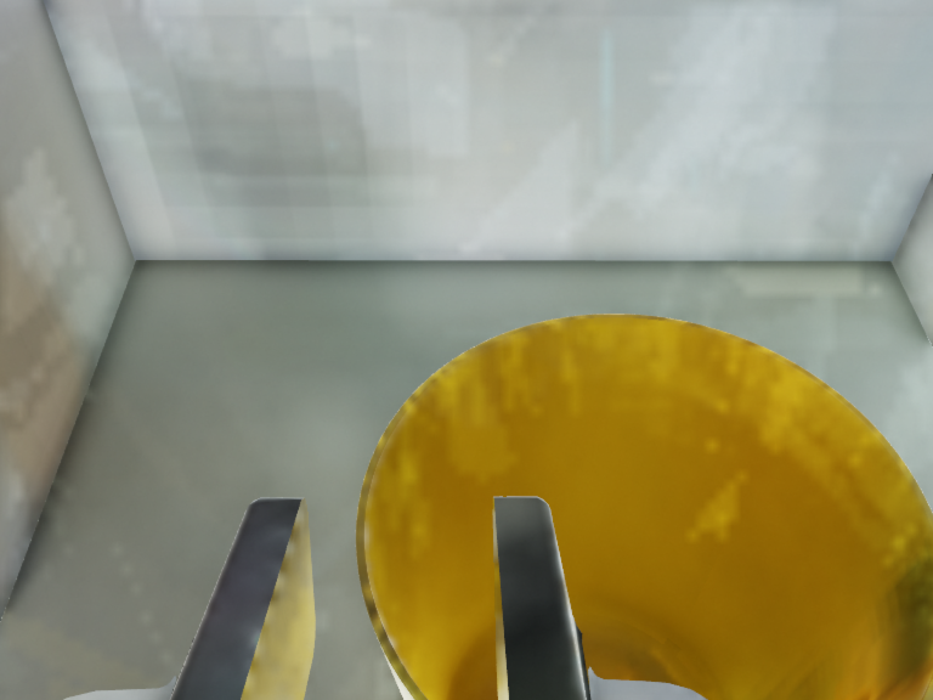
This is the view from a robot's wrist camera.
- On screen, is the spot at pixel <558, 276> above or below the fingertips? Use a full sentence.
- In the photo, the spot at pixel <558, 276> is above the fingertips.
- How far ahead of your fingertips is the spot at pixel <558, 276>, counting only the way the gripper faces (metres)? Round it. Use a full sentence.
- Only counting the approach direction, the spot at pixel <558, 276> is forward of the fingertip plane by 0.18 metres.
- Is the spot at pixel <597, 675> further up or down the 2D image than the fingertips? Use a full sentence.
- The spot at pixel <597, 675> is further down in the 2D image.
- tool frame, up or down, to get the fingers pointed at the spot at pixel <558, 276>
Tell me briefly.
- Move the gripper down.
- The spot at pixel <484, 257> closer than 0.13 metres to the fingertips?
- No.
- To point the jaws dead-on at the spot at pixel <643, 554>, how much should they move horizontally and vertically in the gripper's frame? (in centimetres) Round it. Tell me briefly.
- Move 4 centimetres right and 4 centimetres down.
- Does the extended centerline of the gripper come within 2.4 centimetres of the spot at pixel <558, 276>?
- No.
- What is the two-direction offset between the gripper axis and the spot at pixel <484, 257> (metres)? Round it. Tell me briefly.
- Go 0.01 metres right and 0.02 metres down.
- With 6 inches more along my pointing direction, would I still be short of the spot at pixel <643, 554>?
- No.
